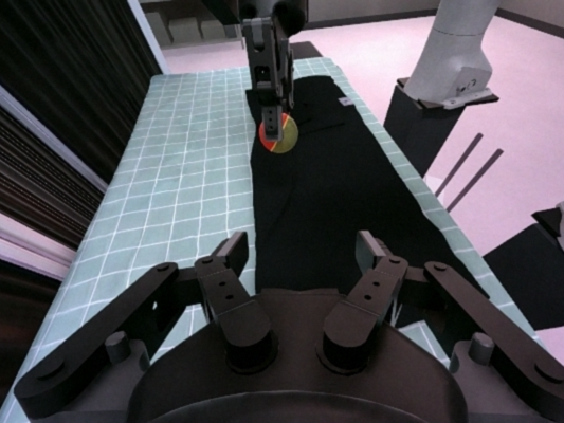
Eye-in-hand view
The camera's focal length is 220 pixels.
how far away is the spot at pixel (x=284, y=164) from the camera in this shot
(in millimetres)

438mm

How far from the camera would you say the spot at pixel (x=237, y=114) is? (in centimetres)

57.4cm

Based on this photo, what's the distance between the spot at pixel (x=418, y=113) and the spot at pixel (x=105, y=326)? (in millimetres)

688mm

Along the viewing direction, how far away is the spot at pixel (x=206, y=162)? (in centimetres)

47.3cm

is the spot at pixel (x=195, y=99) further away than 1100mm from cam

no

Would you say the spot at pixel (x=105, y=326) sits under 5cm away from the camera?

no

